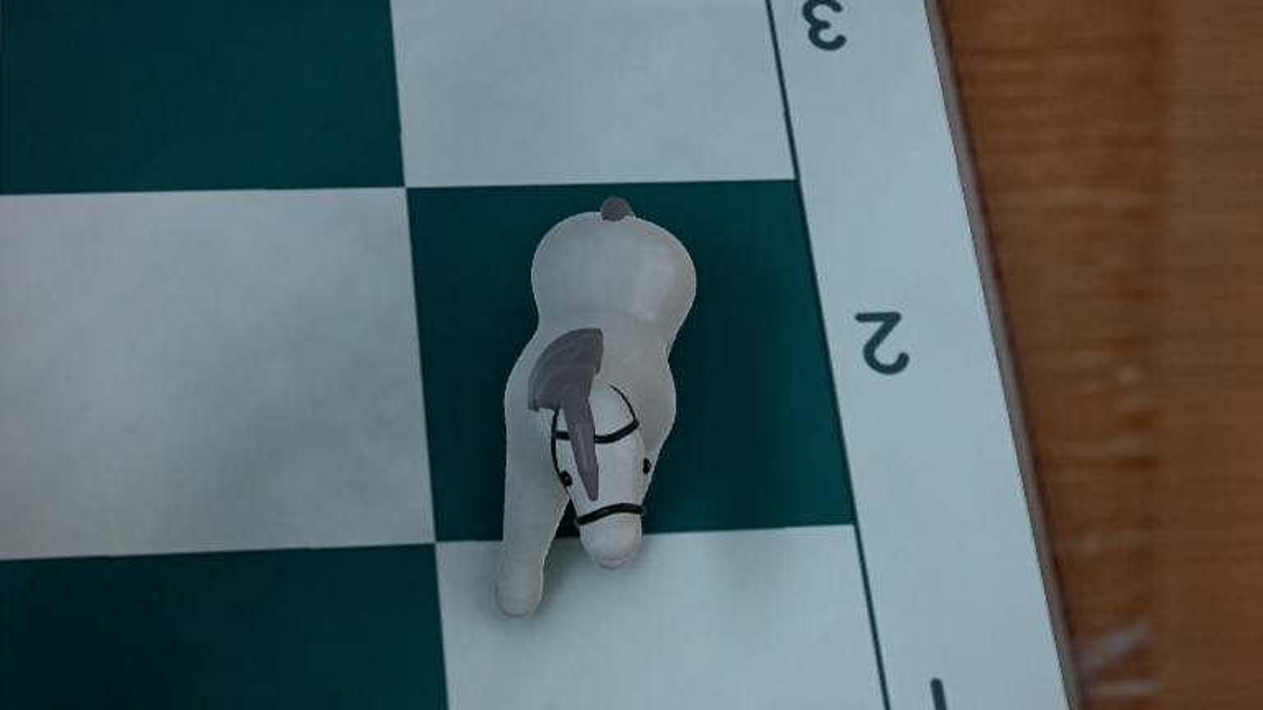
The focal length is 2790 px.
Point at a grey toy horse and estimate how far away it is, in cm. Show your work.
Position in the image: (599, 324)
Endpoints: (505, 397), (672, 425)
Size in pixels = sqrt((672 - 505)^2 + (425 - 397)^2) = 169 px
True size: about 2.1 cm
Depth = focal length * true size / size in pixels = 2790 * 2.1 / 169 = 34.7 cm
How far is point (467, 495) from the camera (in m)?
0.375
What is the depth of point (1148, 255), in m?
0.413
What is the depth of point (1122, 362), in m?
0.402
